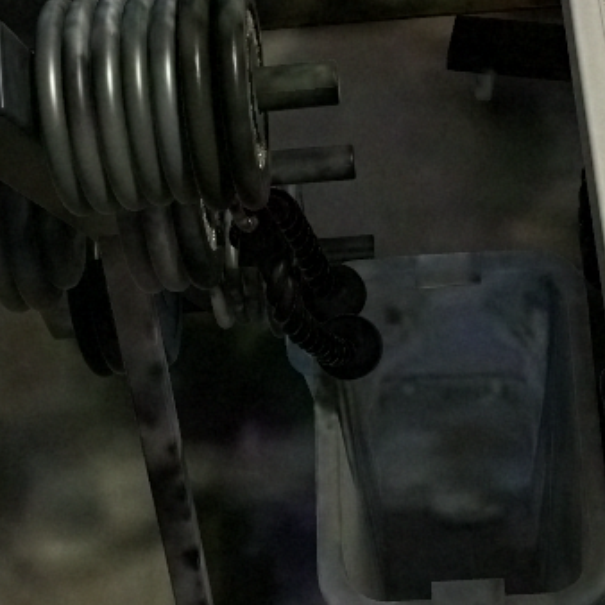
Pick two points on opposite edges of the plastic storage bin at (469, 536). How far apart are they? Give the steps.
Actual span ≈ 26.4 cm
Edges: (315, 473), (603, 457)
Apparent span = √((603 - 315)² + (473 - 457)²) = 288 px
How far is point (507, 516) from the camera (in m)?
1.870
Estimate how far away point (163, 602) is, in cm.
184.3
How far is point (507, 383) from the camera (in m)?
1.782
